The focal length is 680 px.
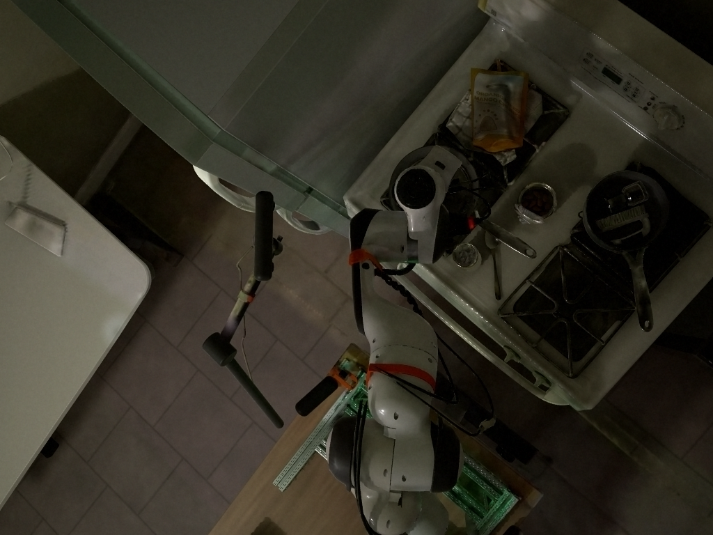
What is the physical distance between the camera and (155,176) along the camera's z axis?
2.816 m

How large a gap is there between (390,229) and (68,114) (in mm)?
1746

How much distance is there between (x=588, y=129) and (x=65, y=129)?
1.872m

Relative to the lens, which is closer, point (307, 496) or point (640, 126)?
point (640, 126)

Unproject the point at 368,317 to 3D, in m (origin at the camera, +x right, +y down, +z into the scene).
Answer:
(0.020, 0.082, 1.129)

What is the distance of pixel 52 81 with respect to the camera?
2.321 m

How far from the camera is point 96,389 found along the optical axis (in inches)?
110.68

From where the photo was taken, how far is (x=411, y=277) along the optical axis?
8.357ft

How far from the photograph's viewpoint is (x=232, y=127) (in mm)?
1098

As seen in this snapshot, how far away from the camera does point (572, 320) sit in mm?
1557

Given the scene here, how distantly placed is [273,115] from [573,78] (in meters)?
0.760

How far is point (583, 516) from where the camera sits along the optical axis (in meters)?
2.355

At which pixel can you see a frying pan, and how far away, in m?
(520, 245), 1.467 m

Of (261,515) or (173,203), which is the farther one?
(173,203)

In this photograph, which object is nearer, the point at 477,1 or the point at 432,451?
the point at 432,451

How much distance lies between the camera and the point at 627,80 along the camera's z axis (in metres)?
1.337

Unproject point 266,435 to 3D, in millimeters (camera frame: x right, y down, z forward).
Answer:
(-347, 645, 2633)

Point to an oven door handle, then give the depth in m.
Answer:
(530, 386), 1.677 m

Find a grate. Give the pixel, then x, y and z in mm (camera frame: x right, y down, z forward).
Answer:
(551,326), at (431, 130, 1510)

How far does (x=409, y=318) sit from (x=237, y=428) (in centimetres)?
174.1
